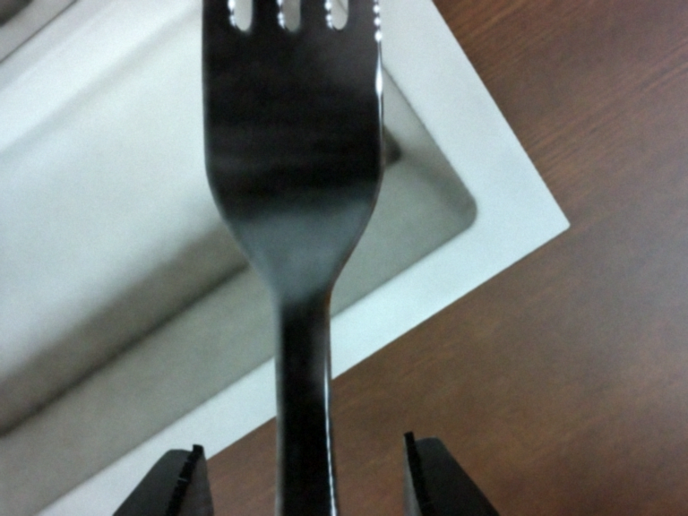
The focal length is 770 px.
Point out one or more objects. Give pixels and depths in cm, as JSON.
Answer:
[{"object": "silver fork", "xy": [288, 94], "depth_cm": 10.8}]

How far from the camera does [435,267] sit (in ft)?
0.660

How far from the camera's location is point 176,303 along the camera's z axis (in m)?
0.257

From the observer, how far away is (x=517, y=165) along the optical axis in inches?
7.54

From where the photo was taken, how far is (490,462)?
298mm

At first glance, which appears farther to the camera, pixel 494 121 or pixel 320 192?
pixel 494 121

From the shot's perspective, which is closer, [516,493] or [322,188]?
[322,188]

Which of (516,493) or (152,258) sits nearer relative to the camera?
(152,258)

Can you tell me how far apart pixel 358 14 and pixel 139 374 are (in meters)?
0.172

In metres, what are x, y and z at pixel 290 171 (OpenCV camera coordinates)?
(-0.008, -0.012, 0.109)

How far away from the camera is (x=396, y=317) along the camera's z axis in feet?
0.678

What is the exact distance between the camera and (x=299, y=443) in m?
0.102

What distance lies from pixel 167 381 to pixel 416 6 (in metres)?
0.131

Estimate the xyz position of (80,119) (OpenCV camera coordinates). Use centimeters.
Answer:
(-7.9, -4.1, 22.9)

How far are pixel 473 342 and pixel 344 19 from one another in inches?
5.36

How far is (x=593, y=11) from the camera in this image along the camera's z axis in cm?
23.0

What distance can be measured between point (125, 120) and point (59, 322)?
74 mm

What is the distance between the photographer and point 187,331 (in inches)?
9.69
